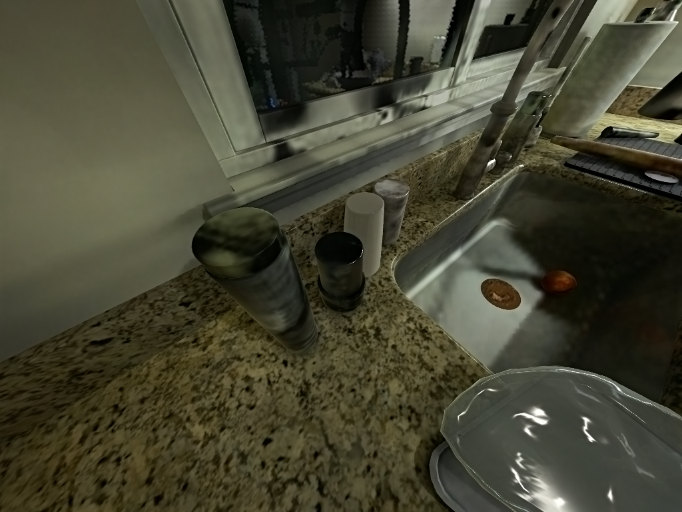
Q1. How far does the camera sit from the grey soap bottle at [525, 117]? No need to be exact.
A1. 57 centimetres

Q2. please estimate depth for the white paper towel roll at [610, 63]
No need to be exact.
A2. 62 centimetres

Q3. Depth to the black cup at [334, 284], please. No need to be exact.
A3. 30 centimetres

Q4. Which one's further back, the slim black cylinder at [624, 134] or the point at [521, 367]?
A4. The slim black cylinder at [624, 134]

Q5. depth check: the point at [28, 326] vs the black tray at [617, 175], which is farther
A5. The black tray at [617, 175]

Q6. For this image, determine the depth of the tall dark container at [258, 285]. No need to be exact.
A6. 15 centimetres

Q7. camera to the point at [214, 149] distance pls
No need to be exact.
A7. 26 centimetres

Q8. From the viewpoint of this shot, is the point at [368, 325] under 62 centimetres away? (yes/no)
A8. Yes

